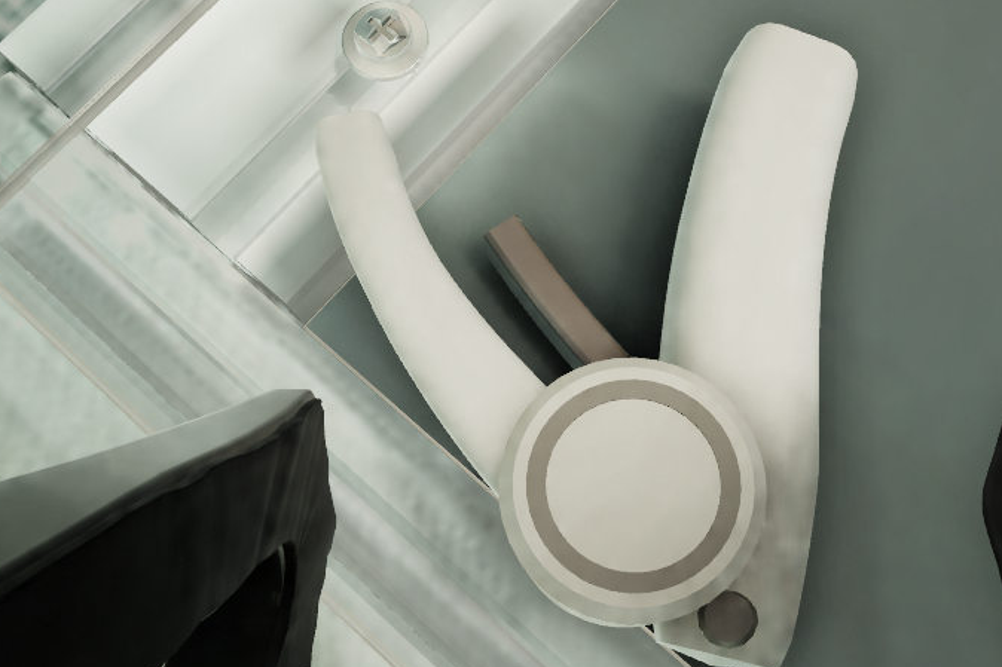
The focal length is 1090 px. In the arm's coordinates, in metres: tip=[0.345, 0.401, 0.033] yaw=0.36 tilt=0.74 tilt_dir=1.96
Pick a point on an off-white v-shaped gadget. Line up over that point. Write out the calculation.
Off-white v-shaped gadget: pixel (602, 465)
Going straight down, the gripper lands at: (650, 482)
Offset right in the picture ≈ -0.004 m
Offset up in the picture ≈ 0.001 m
Picture right, in the arm's axes = (cos(yaw), sin(yaw)) = (cos(0.36), sin(0.36)) = (0.936, 0.352)
Picture up, in the arm's axes = (-sin(yaw), cos(yaw)) = (-0.352, 0.936)
Move = offset right × picture right + offset up × picture up = -0.004 × (0.936, 0.352) + 0.001 × (-0.352, 0.936) = (-0.004, 0.000) m
Goal = tip + move = (0.345, 0.401) + (-0.004, 0.000) = (0.341, 0.401) m
Length of the move = √((-0.004)² + 0.000²) = 0.004 m
Lined up to begin with (within 0.02 m)? 0.004 < 0.02, so yes
